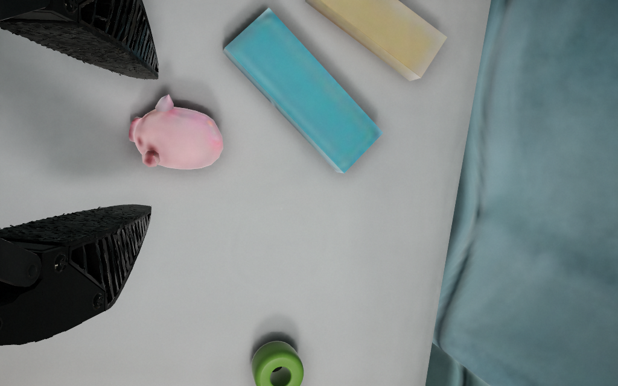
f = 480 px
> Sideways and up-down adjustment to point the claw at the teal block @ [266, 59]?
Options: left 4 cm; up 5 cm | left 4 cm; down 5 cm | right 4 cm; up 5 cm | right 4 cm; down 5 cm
right 4 cm; up 5 cm
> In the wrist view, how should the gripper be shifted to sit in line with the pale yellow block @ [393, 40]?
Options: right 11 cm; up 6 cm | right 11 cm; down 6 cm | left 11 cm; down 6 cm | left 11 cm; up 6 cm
right 11 cm; up 6 cm
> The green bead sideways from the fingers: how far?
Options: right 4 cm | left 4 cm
right 4 cm
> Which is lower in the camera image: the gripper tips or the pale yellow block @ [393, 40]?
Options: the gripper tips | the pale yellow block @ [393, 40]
the gripper tips
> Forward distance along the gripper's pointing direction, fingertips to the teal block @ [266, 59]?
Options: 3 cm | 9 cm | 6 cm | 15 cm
6 cm
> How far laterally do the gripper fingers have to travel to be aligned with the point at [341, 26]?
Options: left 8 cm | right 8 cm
right 8 cm
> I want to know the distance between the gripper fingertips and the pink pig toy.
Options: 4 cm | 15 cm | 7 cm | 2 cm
4 cm
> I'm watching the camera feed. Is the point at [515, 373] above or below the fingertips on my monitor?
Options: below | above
below
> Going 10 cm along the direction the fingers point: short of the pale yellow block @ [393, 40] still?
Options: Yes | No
No
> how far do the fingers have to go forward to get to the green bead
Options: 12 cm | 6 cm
6 cm
